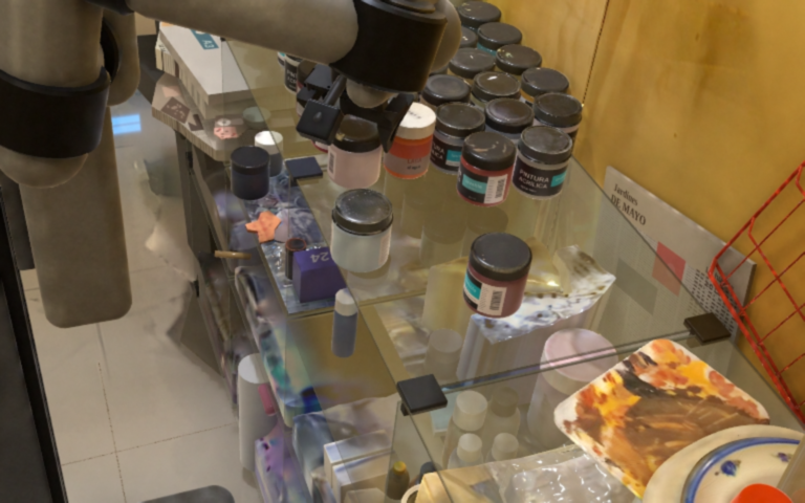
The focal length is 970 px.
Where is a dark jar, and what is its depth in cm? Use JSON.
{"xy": [244, 167], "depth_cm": 160.1}
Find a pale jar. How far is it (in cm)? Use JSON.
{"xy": [362, 246], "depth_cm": 109.6}
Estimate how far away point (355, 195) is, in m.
1.114
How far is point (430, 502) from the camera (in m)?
1.052
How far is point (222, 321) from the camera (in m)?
2.196
